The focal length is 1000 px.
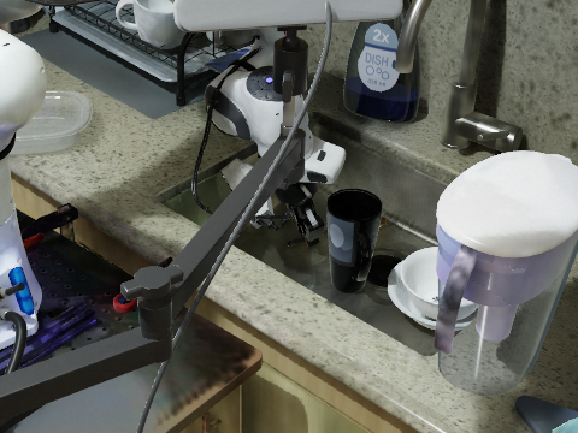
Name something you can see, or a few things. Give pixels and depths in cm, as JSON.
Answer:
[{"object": "pitcher lid", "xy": [513, 190], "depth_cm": 110.1}, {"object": "pitcher reservoir", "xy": [471, 294], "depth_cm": 108.8}, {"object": "black mug", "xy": [351, 255], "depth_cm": 154.2}, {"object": "water filter pitcher", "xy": [490, 340], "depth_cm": 113.2}]

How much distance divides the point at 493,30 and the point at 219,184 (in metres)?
0.512

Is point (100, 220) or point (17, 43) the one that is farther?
point (100, 220)

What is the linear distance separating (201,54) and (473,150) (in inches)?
21.46

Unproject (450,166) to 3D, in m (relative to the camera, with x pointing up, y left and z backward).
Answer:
(0.082, -0.267, -1.638)

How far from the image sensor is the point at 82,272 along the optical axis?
1.377m

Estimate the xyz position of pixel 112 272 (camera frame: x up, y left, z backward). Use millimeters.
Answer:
(-78, 246, -1400)

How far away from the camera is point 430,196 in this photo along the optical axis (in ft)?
5.533

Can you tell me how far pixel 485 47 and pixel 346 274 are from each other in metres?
0.440

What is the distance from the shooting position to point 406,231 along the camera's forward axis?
5.741 ft

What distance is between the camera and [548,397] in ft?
3.987

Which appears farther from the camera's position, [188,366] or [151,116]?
[151,116]

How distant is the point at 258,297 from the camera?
53.34 inches

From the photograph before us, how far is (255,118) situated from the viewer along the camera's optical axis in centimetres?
146.4

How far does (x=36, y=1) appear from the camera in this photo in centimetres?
107.0

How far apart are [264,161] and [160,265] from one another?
1.905 ft

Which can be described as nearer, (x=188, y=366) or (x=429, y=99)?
(x=188, y=366)

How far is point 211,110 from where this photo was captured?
4.904 feet
